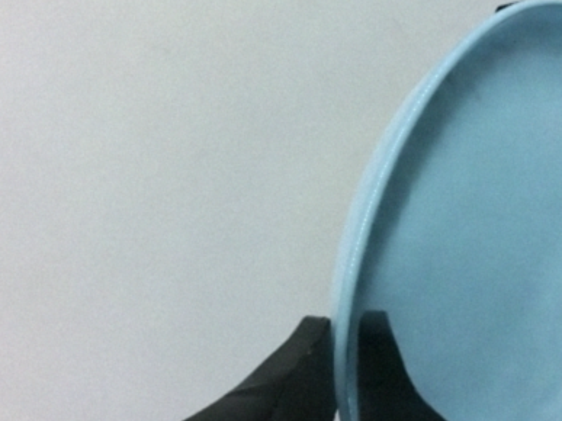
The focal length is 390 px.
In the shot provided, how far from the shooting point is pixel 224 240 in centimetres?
37.6

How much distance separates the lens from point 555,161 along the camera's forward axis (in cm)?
10.7

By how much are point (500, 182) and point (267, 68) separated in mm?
302

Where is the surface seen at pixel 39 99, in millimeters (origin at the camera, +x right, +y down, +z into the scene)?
(-220, -98, 295)

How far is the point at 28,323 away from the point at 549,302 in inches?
16.38

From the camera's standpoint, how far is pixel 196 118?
13.65 inches

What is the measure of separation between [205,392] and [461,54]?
0.42 m

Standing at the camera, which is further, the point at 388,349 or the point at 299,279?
the point at 299,279

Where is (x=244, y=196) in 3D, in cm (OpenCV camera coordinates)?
(-3.5, -1.3, 37.5)

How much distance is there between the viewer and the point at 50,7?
0.28 metres

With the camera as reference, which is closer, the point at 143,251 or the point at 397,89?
the point at 143,251

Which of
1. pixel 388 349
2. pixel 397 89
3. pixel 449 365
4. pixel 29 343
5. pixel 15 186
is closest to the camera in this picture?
pixel 388 349

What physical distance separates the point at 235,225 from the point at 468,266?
294mm

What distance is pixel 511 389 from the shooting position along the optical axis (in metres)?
0.12

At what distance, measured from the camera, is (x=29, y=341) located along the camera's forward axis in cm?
32.2

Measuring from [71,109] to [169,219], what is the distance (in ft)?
0.45

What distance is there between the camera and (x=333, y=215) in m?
0.41

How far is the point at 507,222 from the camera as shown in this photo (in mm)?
103

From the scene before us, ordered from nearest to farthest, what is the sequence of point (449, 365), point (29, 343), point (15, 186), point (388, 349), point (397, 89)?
point (388, 349) < point (449, 365) < point (15, 186) < point (29, 343) < point (397, 89)

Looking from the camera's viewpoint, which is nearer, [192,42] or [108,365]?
[192,42]

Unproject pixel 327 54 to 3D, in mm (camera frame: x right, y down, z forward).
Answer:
(41, -161, 376)

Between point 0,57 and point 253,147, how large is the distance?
0.869 feet

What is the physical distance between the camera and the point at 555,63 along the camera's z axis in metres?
0.10
